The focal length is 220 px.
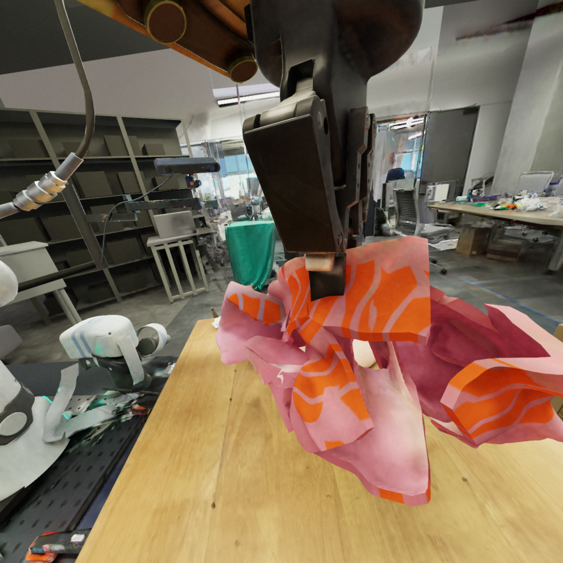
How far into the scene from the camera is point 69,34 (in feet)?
0.530

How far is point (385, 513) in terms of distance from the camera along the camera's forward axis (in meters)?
0.242

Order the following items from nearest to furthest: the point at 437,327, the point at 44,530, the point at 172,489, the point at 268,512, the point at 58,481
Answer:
the point at 437,327 → the point at 268,512 → the point at 172,489 → the point at 44,530 → the point at 58,481

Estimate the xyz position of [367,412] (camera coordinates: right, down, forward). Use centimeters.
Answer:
(4.0, 6.1, 10.2)

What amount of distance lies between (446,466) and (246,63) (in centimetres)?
46.4

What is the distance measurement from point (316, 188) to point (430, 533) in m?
0.357

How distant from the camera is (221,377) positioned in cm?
44.6

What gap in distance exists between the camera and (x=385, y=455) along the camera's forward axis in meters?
0.145

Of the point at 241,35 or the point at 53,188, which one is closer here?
the point at 241,35

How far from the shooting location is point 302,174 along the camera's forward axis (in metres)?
0.076

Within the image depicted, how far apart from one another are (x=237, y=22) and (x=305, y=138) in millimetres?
135

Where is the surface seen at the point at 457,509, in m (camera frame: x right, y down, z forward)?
(0.192, 0.249, 0.238)

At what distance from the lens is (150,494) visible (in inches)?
11.04

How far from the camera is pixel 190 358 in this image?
0.510 meters

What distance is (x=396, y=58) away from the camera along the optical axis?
10.7cm

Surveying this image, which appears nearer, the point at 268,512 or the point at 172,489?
the point at 268,512

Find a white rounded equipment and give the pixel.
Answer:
(119, 330)

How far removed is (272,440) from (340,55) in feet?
1.329
